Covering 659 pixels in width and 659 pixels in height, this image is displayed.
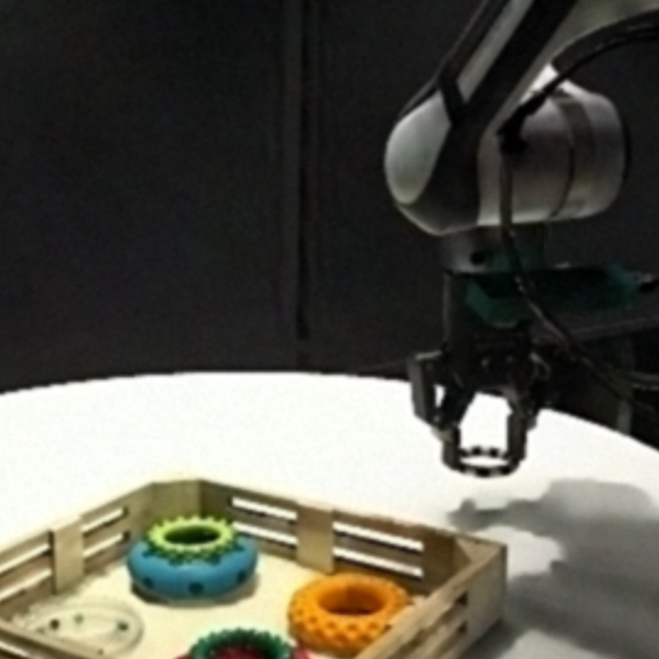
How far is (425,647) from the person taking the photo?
2.431ft

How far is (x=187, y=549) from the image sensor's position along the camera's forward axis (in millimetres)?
859

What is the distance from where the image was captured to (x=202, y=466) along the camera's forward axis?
1.154m

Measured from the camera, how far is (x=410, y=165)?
33.21 inches

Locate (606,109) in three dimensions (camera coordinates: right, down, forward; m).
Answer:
(0.201, -0.161, 0.878)

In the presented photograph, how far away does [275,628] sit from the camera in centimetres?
82.5

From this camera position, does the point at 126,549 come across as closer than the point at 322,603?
No

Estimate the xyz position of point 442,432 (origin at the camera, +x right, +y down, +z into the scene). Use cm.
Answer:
(9.6, 8.8, 102.2)

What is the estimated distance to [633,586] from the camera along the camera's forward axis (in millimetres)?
900

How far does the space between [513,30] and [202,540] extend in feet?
1.451

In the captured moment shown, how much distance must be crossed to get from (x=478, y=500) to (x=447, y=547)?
21.7 centimetres

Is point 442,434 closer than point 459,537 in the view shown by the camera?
No

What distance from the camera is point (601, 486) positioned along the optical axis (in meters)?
1.108

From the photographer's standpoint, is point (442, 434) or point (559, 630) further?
point (442, 434)

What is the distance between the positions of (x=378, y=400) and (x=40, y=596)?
0.592 metres

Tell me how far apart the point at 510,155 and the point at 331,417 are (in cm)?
57.4

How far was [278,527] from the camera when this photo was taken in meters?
0.935

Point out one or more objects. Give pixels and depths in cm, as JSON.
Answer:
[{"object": "dimpled ring", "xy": [376, 596], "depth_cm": 83.9}, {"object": "blue ring", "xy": [243, 557], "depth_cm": 87.8}, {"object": "dark green ring", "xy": [209, 647], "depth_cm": 72.7}]
